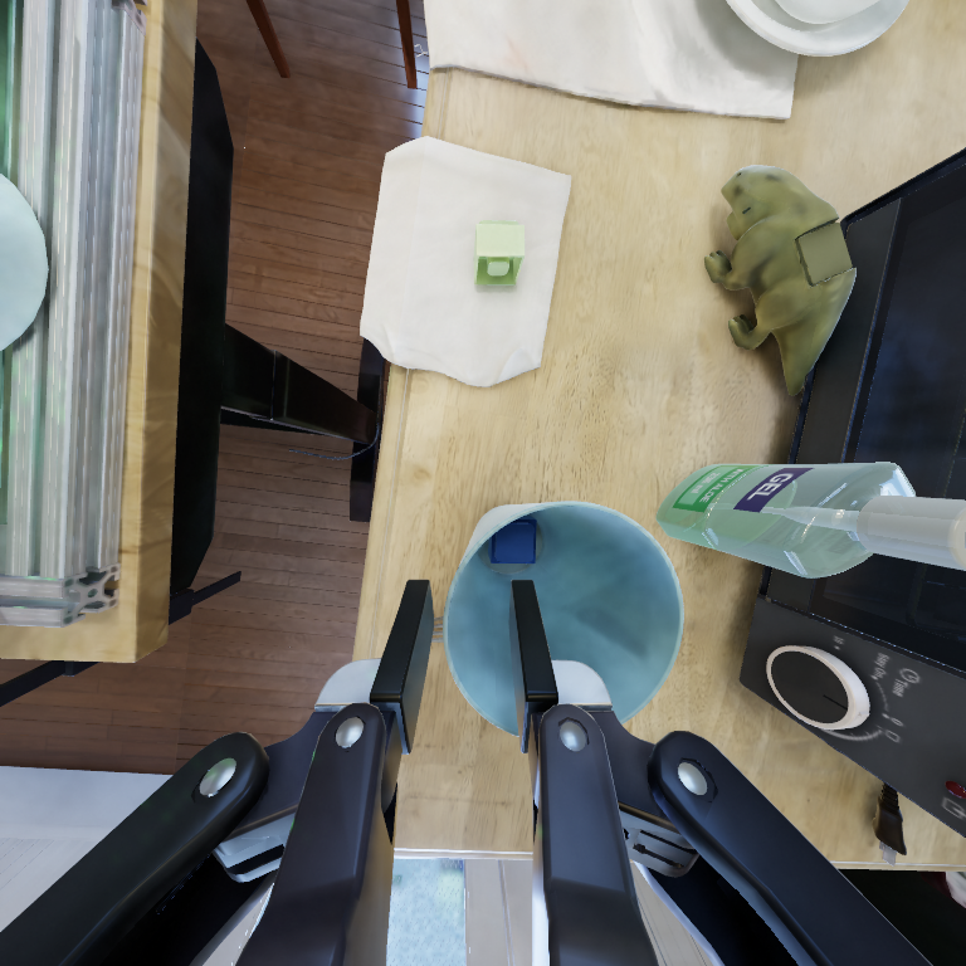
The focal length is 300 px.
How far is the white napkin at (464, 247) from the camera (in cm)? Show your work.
Actual span ≈ 16.2 cm
Edge pixels: (443, 373), (481, 152)
Span in pixels = sqrt((481 - 443)^2 + (373 - 152)^2) = 224 px
Depth = focal length * actual span / span in pixels = 300 * 16.2 / 224 = 21.7 cm
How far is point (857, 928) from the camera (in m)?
0.036
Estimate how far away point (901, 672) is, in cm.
16.0
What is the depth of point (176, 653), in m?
1.081
